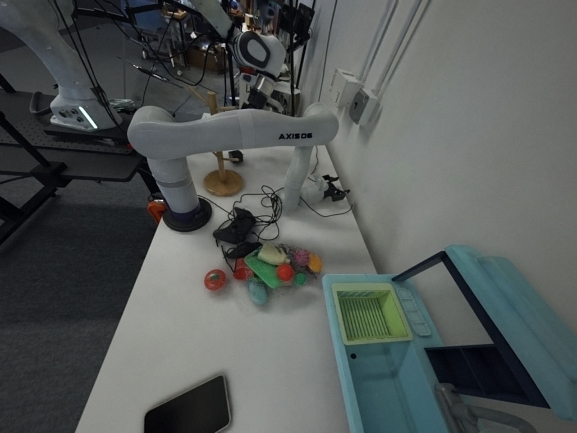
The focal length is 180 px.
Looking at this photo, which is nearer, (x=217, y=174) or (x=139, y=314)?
(x=139, y=314)

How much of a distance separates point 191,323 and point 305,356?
307mm

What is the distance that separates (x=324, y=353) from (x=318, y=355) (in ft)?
0.063

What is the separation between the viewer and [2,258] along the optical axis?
109.3cm

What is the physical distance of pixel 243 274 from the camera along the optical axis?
0.556 meters

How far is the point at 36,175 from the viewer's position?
1.974 feet

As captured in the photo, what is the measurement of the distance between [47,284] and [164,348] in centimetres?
128.6

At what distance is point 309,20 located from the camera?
4.488 ft

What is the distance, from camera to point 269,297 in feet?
1.750

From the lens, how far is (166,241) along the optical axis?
0.584 m

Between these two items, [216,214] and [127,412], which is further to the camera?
[216,214]

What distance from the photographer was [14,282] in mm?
1031

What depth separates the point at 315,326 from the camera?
508 mm

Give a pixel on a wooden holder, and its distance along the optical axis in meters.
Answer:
(221, 181), 0.766 meters

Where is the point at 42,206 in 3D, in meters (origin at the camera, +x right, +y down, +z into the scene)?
(-1.824, -0.072, 1.330)

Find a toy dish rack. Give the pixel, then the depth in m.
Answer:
[393,327], 0.475 m

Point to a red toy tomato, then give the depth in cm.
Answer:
[217, 271], 50.6 cm

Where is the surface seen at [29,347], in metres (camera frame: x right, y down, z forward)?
(-1.283, 0.648, 0.887)

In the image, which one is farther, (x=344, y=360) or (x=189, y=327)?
(x=189, y=327)

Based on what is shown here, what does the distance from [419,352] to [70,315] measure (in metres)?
1.629
